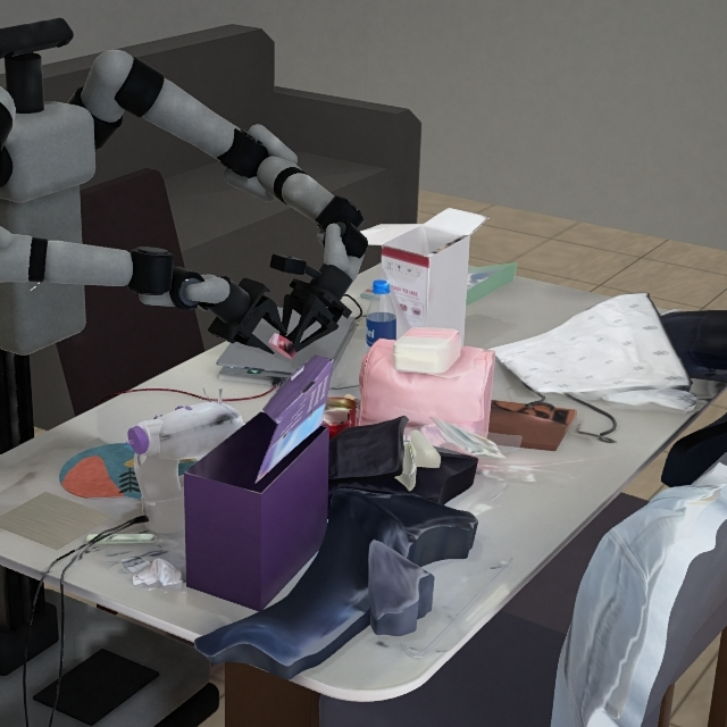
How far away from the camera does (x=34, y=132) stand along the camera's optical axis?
2.385m

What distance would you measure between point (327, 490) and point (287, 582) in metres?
0.157

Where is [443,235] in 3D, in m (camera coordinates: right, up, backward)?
(0.155, 0.248, -2.859)

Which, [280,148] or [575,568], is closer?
[280,148]

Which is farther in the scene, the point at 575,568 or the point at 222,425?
the point at 575,568

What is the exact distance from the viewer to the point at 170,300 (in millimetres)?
2165

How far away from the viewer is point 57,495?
231.8 centimetres

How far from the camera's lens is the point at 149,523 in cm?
222.1

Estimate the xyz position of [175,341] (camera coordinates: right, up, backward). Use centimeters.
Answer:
(-44.1, 5.2, -346.0)

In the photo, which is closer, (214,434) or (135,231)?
(214,434)

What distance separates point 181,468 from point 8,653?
700 millimetres

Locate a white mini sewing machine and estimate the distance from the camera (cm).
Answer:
(192, 437), 217.4 cm

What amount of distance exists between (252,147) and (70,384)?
89.0cm

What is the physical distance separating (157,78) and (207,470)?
2.618 ft

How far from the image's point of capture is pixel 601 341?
9.446 feet

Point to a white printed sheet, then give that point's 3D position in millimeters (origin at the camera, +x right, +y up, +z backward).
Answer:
(608, 343), at (475, 39, -2864)

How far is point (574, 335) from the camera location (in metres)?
2.933

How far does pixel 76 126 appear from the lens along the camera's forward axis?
246.3 cm

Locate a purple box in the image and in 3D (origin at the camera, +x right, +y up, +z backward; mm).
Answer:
(250, 507), at (-151, -192, -1974)

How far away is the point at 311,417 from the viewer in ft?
6.812
